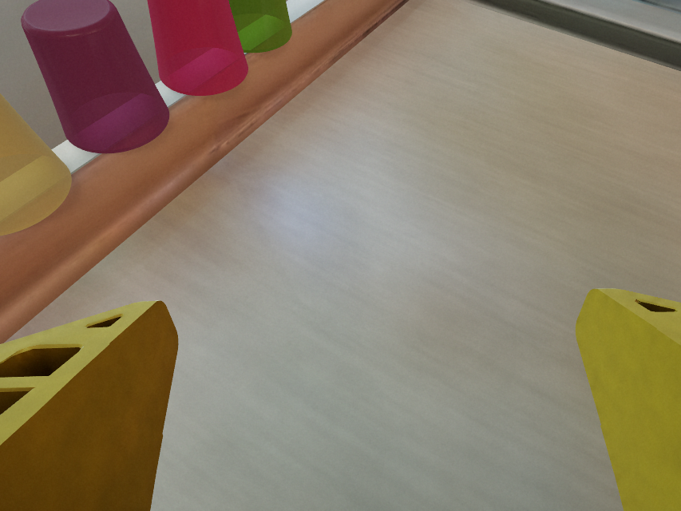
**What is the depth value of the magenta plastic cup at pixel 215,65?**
35.1 cm

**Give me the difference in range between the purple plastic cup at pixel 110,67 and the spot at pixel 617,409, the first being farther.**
20.1 cm

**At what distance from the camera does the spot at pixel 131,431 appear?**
7.9 cm

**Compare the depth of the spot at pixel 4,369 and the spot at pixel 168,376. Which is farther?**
the spot at pixel 168,376

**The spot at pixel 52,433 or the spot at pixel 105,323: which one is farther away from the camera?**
the spot at pixel 105,323

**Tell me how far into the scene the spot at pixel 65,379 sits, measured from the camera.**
6.3 cm

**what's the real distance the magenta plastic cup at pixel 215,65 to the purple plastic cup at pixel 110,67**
9.1 cm

